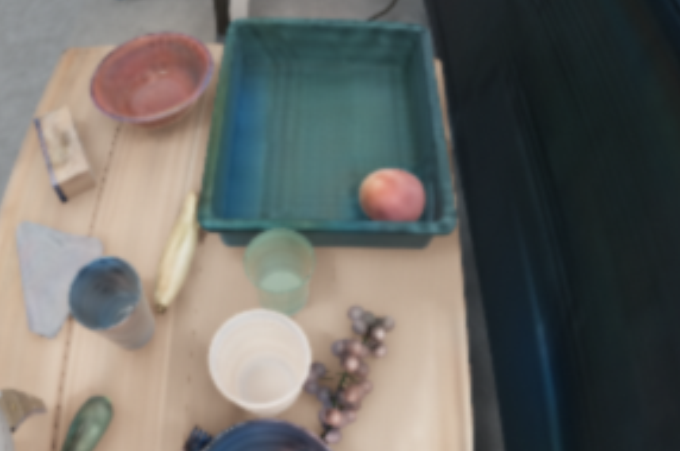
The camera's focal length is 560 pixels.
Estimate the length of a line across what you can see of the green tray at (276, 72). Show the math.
True span ≈ 26.8 cm
Opposite edges: (209, 130), (444, 135)
Apparent span = sqrt((444 - 209)^2 + (135 - 130)^2) = 235 px
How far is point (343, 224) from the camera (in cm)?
56.7
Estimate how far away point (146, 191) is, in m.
0.645
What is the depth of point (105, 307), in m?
0.551
